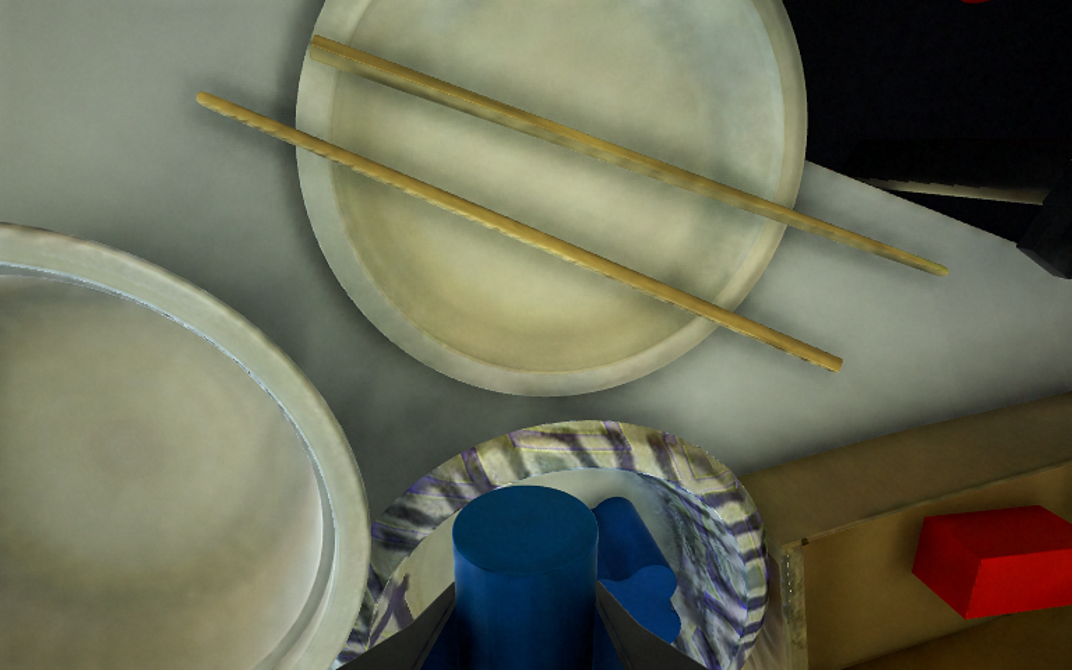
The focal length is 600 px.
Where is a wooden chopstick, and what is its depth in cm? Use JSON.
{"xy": [462, 101], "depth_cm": 16.1}
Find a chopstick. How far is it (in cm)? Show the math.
Location: (553, 246)
Edges: (196, 95), (841, 367)
Size in pixels = sqrt((841 - 196)^2 + (367 - 95)^2) = 700 px
True size ≈ 21.0 cm
Depth = focal length * true size / size in pixels = 600 * 21.0 / 700 = 18.0 cm
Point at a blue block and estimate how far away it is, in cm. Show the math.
Location: (536, 545)
Edges: (455, 577), (597, 577)
Size in pixels = 597 - 455 = 142 px
True size ≈ 2.8 cm
Depth = focal length * true size / size in pixels = 600 * 2.8 / 142 = 11.8 cm
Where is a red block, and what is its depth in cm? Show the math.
Location: (972, 557)
Edges: (987, 510), (998, 614)
Size in pixels = sqrt((998 - 987)^2 + (614 - 510)^2) = 105 px
True size ≈ 4.2 cm
Depth = focal length * true size / size in pixels = 600 * 4.2 / 105 = 24.0 cm
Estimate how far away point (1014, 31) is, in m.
0.994
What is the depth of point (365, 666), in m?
0.094
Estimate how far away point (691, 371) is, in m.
0.223
